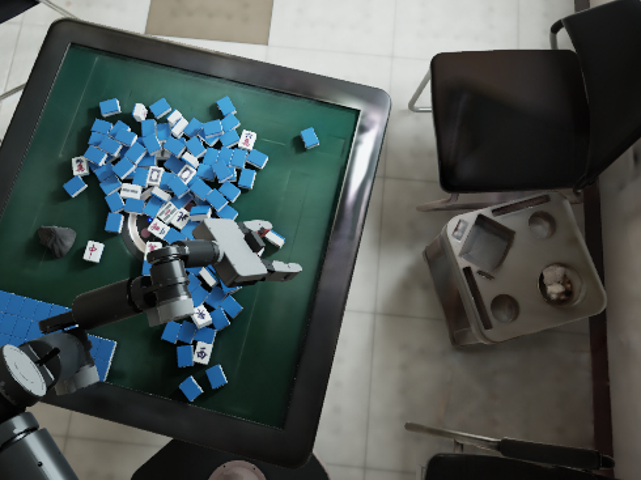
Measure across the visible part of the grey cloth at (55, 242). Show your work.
True size ≈ 7.7 cm
Edge pixels: (40, 242), (72, 242)
Apparent size = 72 − 40 = 32 px
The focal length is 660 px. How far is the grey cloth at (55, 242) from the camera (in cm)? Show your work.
Depth = focal length × true size / apparent size = 660 × 7.7 / 32 = 158.8 cm
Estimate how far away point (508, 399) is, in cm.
225.3
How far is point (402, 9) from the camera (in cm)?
269.8
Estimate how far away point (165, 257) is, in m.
1.127
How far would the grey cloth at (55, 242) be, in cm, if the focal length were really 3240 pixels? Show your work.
Depth = focal length × true size / apparent size = 3240 × 7.7 / 32 = 779.6 cm
